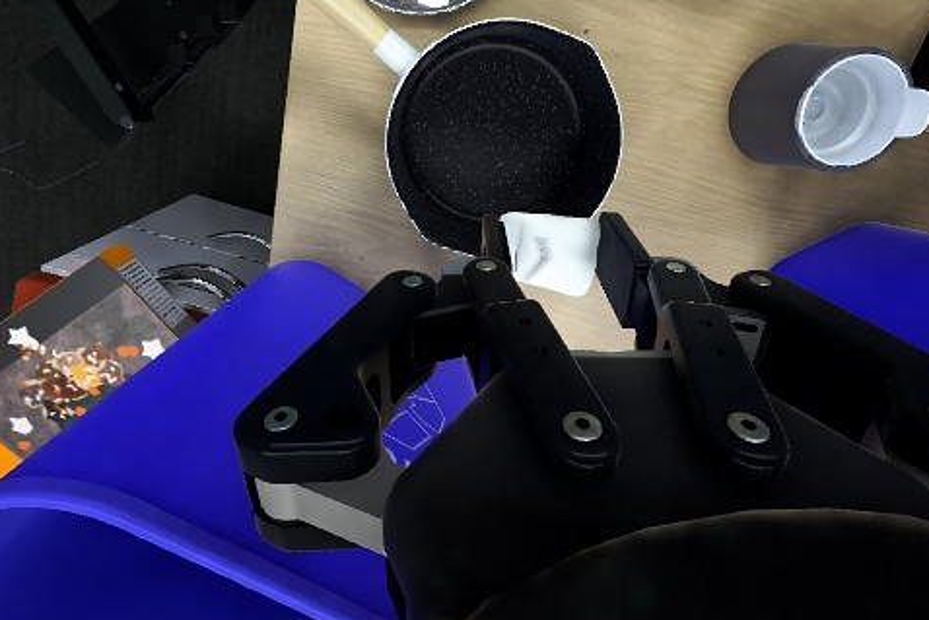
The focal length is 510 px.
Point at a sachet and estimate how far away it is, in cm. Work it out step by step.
Location: (572, 265)
Edges: (542, 287), (550, 213)
Size in pixels = √((550 - 542)² + (287 - 213)²) = 74 px
Physical size ≈ 2.6 cm
Distance = focal length · physical size / size in pixels = 510 · 2.6 / 74 = 17.9 cm
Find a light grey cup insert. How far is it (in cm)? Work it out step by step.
Location: (873, 102)
Edges: (798, 137), (907, 83)
Size in pixels = √((907 - 798)² + (137 - 83)²) = 122 px
Physical size ≈ 8.4 cm
Distance = focal length · physical size / size in pixels = 510 · 8.4 / 122 = 35.1 cm
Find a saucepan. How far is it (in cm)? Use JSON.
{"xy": [535, 119], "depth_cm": 42.3}
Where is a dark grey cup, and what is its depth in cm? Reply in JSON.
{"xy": [786, 67], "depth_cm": 37.7}
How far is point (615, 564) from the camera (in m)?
0.04
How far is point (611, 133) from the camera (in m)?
0.36
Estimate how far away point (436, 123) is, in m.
0.42
